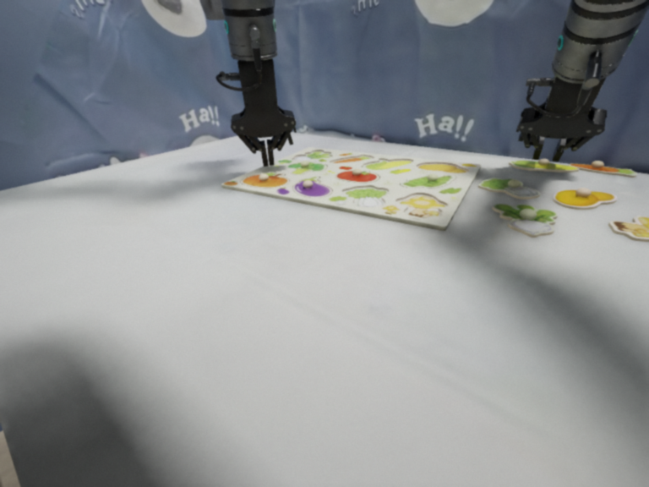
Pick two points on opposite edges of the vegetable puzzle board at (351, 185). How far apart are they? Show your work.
True size: about 30.0 cm
Edge pixels: (241, 175), (464, 197)
Size in pixels = sqrt((464 - 241)^2 + (197 - 175)^2) = 224 px
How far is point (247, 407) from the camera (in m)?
0.155
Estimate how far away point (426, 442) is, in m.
0.137
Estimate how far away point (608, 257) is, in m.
0.252
